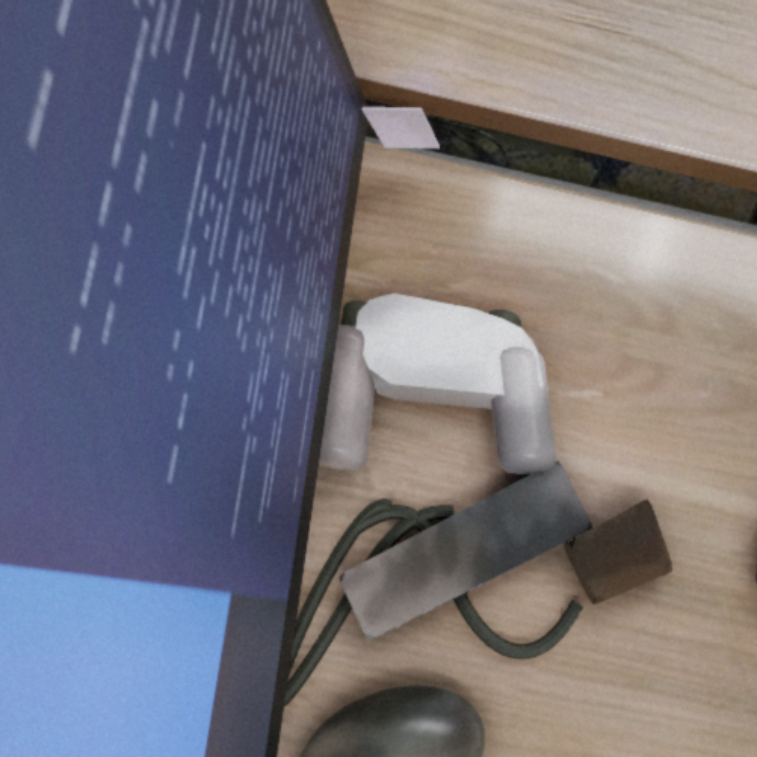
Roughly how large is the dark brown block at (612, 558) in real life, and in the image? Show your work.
True size: about 5.9 cm
Edges: (577, 576), (661, 534)
Size in pixels = sqrt((661 - 577)^2 + (576 - 534)^2) = 94 px
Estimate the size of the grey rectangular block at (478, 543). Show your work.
True size: about 15.4 cm
Edges: (352, 606), (577, 494)
Size in pixels = sqrt((577 - 352)^2 + (606 - 494)^2) = 251 px
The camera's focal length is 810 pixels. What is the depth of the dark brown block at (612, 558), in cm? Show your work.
Distance from the camera = focal length * true size / size in pixels = 810 * 5.9 / 94 = 50.8 cm
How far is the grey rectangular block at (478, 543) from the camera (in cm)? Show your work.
Distance from the camera = focal length * true size / size in pixels = 810 * 15.4 / 251 = 49.7 cm
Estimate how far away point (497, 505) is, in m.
0.51
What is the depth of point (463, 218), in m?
0.57
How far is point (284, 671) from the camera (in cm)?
45.0
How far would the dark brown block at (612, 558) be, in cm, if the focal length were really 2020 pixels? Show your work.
Distance from the camera = focal length * true size / size in pixels = 2020 * 5.9 / 94 = 126.8 cm
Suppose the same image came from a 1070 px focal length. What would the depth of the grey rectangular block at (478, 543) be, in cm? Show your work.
Distance from the camera = focal length * true size / size in pixels = 1070 * 15.4 / 251 = 65.6 cm
